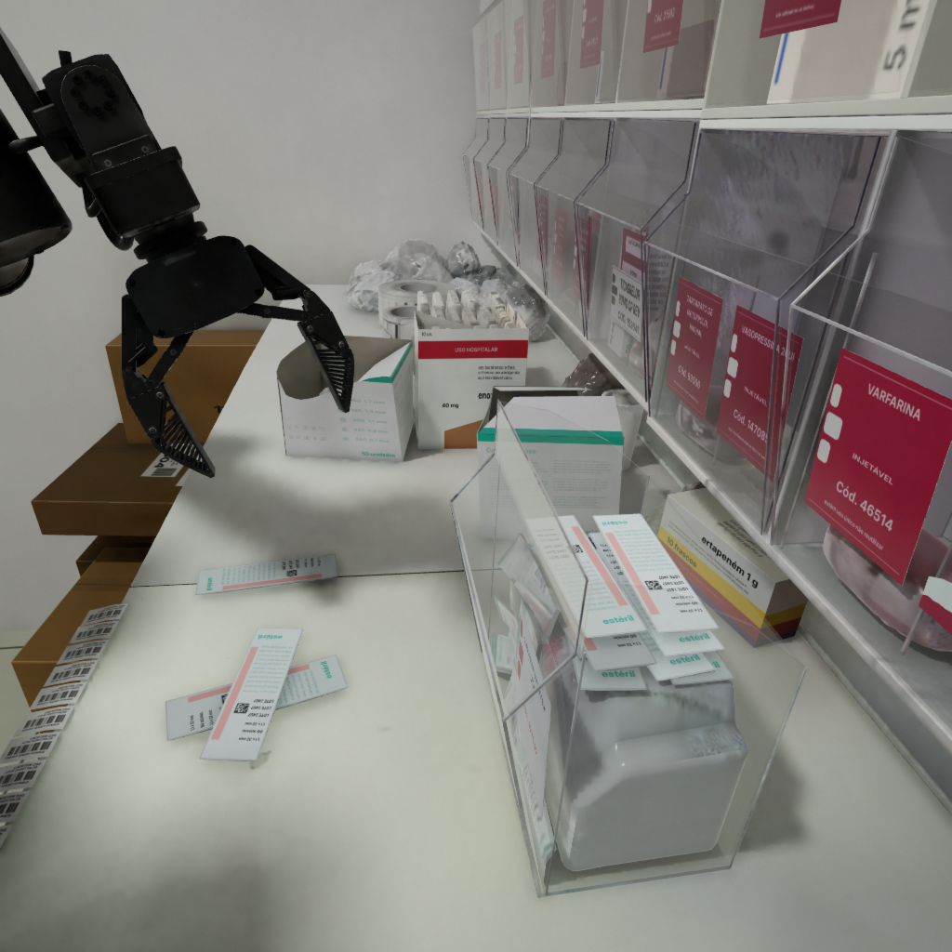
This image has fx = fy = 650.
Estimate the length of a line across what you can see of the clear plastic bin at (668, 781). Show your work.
True size ≈ 27.4 cm
Opposite edges: (593, 433), (692, 874)
Size in pixels = sqrt((692 - 593)^2 + (874 - 433)^2) = 452 px
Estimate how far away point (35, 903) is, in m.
0.35
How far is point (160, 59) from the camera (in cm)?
141.3
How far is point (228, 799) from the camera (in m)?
0.41
